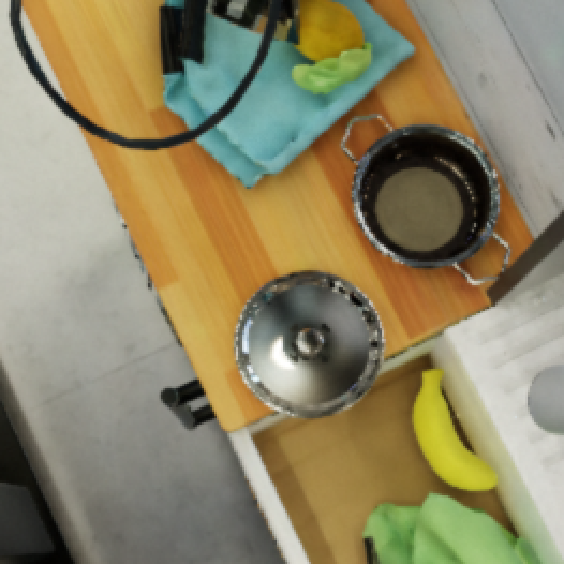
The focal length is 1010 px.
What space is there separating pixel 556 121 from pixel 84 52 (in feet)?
1.08

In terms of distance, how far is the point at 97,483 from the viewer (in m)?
1.21

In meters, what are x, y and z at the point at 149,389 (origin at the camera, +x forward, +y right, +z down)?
(1.238, -0.158, 0.130)

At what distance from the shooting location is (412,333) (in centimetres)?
67.2

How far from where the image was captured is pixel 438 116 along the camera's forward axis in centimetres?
71.0

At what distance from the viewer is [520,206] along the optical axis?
690 millimetres

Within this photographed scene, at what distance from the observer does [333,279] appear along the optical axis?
677mm

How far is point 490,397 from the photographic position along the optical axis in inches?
26.07

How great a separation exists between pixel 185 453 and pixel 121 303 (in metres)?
0.20

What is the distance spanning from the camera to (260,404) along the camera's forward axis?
66.1cm

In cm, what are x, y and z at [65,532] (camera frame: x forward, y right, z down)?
(119.6, -24.9, 29.2)

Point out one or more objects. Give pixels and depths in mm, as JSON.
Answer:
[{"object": "silver pot lid", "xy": [309, 320], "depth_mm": 670}, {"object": "yellow squash", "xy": [318, 13], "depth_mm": 675}, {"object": "yellow banana", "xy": [449, 468], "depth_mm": 720}]

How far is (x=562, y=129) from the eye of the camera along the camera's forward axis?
580 millimetres

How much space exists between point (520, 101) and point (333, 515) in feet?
1.04
